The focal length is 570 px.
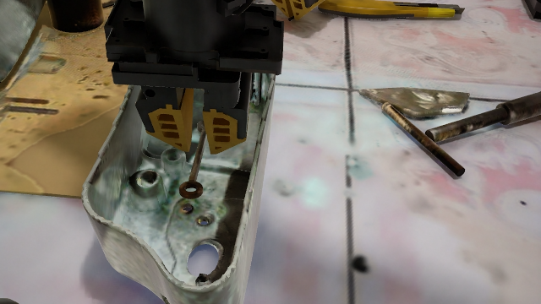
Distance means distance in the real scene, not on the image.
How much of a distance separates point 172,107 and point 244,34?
6.0 centimetres

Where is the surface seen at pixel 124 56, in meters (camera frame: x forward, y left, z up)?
(0.313, 0.080, 0.053)

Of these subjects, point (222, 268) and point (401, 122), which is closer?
point (222, 268)

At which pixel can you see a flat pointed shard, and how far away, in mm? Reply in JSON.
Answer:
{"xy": [433, 101], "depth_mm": 492}

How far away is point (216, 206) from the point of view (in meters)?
0.377

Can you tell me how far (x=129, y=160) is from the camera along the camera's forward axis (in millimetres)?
372

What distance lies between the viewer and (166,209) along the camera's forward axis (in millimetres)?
374

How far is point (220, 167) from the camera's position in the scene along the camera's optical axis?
15.95 inches

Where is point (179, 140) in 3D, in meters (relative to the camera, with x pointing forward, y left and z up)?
(0.374, 0.060, 0.007)

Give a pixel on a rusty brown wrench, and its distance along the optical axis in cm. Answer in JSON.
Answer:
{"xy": [190, 195], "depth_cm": 37.2}

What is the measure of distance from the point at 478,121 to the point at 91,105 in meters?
0.316

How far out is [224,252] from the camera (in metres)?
0.347

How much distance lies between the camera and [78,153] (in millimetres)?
421

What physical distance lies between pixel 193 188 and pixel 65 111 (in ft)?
0.479

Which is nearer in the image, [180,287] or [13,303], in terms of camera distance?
[13,303]

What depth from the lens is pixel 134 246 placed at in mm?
281

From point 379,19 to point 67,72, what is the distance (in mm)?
331

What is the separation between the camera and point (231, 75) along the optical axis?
0.324 m

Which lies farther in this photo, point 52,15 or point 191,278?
point 52,15
